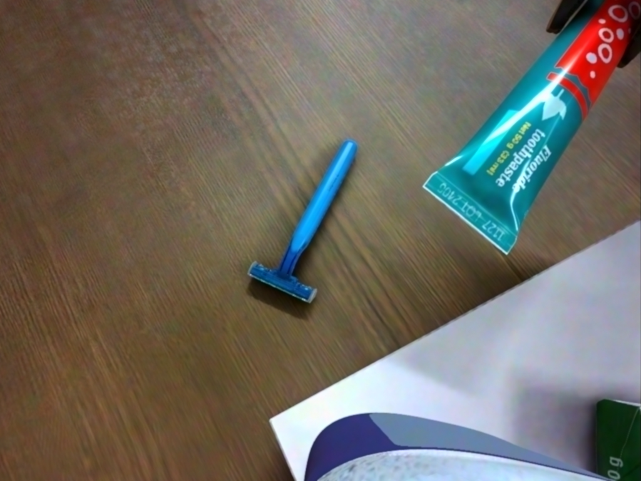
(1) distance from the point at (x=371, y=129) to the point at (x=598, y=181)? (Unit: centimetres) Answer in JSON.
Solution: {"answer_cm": 15.7}
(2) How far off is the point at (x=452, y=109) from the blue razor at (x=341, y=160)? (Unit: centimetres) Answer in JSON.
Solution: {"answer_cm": 9.6}
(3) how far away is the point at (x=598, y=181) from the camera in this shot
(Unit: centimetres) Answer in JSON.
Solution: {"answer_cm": 28.8}
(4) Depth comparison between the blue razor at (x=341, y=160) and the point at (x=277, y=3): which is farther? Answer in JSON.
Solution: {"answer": "point at (x=277, y=3)"}
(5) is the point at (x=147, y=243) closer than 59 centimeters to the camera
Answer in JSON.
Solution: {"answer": true}
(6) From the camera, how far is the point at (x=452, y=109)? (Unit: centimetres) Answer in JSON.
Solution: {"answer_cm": 31.0}
